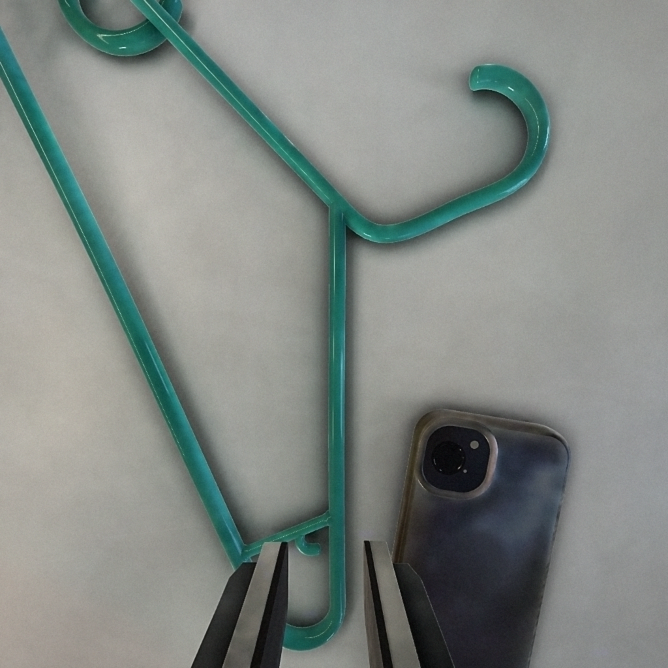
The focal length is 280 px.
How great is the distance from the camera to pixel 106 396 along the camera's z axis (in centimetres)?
15.2

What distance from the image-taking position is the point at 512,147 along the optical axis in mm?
144

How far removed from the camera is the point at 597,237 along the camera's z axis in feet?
0.48

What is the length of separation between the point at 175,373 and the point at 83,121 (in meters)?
0.14

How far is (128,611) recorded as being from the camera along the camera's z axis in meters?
0.16

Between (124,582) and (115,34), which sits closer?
(115,34)

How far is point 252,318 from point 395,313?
0.248 ft

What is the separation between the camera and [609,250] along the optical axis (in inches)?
5.73

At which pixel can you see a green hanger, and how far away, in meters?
(19,87), 0.127 meters

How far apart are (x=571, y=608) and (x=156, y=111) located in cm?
34.5

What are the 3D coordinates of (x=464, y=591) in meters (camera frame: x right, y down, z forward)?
(0.066, 0.131, 0.143)

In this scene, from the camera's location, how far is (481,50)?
142mm

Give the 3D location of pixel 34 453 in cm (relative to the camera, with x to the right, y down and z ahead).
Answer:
(-16.3, 6.5, 15.4)

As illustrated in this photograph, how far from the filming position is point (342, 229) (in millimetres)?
137

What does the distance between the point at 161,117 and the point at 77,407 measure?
0.16 m

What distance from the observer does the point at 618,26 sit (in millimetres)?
141

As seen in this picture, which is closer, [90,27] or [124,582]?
[90,27]
